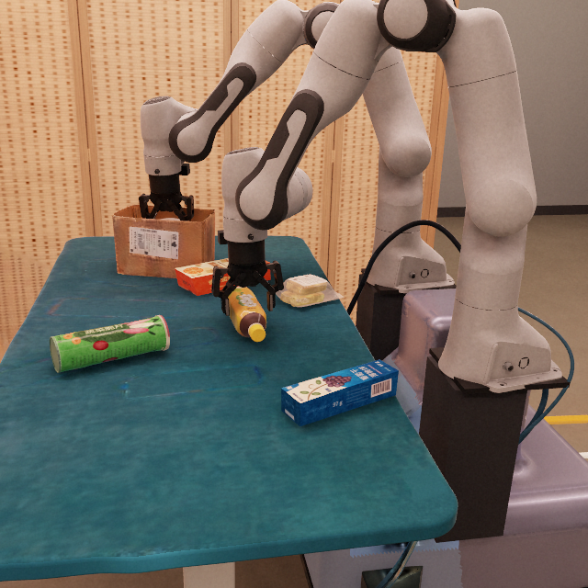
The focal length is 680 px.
distance camera the blue cookie box at pixel (374, 380)
45.1 in
distance camera the packaged food at pixel (311, 292)
61.3 in
distance camera the surface at (549, 530)
56.6 in
distance camera the green chips can at pixel (89, 343)
48.1 in
distance camera the surface at (516, 178)
41.7 in
distance camera the surface at (470, 240)
47.8 in
